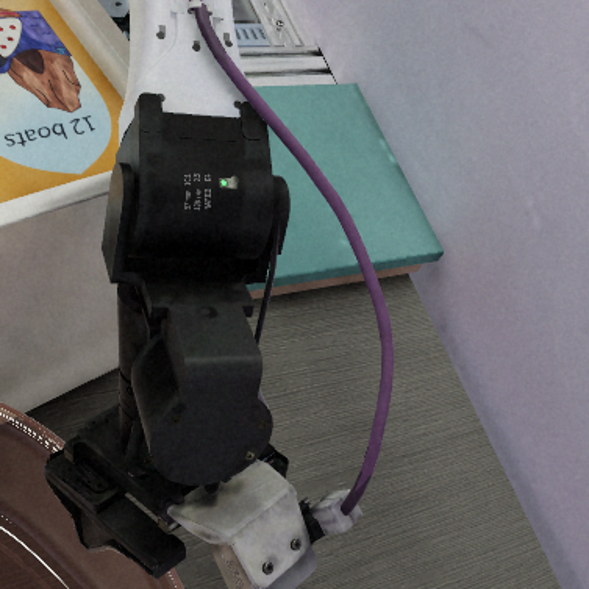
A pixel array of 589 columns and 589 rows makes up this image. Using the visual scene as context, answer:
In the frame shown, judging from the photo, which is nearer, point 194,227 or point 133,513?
point 194,227

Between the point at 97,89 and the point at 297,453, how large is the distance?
35.7 cm

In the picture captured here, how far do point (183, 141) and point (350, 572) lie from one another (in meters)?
0.445

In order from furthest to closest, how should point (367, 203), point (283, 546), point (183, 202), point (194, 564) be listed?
point (367, 203) > point (194, 564) > point (283, 546) > point (183, 202)

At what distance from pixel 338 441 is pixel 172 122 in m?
0.441

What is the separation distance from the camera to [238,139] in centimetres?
43.9

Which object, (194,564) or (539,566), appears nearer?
(194,564)

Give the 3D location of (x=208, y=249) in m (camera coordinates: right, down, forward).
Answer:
(-0.042, -0.023, 0.442)

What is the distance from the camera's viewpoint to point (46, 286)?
571mm

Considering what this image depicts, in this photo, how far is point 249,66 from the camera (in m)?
1.021

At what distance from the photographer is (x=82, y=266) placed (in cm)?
57.8

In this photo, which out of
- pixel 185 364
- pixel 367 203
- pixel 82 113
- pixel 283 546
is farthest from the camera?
pixel 367 203

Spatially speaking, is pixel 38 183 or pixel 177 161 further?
pixel 38 183

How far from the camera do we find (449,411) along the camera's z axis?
2.808 ft

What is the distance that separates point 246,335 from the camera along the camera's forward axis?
0.418 metres

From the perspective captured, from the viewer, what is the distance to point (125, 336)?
47.1cm

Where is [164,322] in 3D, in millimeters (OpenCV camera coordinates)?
(-61, 13, 431)

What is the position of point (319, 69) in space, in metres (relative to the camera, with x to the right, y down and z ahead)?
(0.030, -0.272, 1.059)

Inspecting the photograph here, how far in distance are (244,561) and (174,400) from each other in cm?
10.7

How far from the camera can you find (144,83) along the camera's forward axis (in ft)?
1.416

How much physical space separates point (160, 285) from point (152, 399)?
57 mm

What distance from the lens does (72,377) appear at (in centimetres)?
72.4

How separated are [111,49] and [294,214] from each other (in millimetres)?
319
